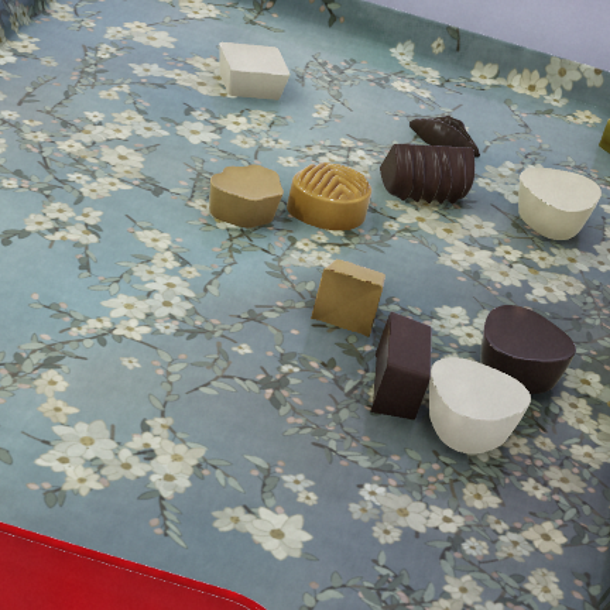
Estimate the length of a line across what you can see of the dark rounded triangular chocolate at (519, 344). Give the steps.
True size ≈ 3.2 cm
Opposite edges: (484, 323), (564, 371)
Size in pixels = √((564 − 484)² + (371 − 323)²) = 93 px
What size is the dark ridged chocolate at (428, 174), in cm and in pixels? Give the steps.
True size ≈ 3.8 cm
Opposite edges: (379, 171), (474, 177)
Size in pixels = √((474 − 379)² + (177 − 171)²) = 95 px
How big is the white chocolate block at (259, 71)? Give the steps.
True size ≈ 3.2 cm
Opposite edges: (220, 68), (290, 74)
Size in pixels = √((290 − 220)² + (74 − 68)²) = 70 px
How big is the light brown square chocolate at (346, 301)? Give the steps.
True size ≈ 2.2 cm
Opposite edges: (339, 327), (357, 265)
Size in pixels = √((357 − 339)² + (327 − 265)²) = 65 px
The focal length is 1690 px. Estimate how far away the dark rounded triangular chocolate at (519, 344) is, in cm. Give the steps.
Distance = focal length × true size / size in pixels = 1690 × 3.2 / 93 = 58.2 cm
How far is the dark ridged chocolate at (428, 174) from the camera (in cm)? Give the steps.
Distance = focal length × true size / size in pixels = 1690 × 3.8 / 95 = 67.6 cm
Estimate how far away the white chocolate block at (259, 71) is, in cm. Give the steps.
Distance = focal length × true size / size in pixels = 1690 × 3.2 / 70 = 77.3 cm
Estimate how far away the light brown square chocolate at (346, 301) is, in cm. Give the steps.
Distance = focal length × true size / size in pixels = 1690 × 2.2 / 65 = 57.2 cm
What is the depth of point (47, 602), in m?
0.40
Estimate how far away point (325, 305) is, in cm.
58.5
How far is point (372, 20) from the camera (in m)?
0.81
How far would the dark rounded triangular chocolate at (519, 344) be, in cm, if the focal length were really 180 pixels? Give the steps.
Distance = focal length × true size / size in pixels = 180 × 3.2 / 93 = 6.2 cm
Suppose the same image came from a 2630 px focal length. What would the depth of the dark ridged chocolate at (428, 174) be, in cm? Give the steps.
Distance = focal length × true size / size in pixels = 2630 × 3.8 / 95 = 105.2 cm
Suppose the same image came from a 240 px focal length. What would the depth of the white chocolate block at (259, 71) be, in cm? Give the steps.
Distance = focal length × true size / size in pixels = 240 × 3.2 / 70 = 11.0 cm
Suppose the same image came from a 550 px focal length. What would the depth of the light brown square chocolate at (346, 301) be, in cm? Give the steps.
Distance = focal length × true size / size in pixels = 550 × 2.2 / 65 = 18.6 cm
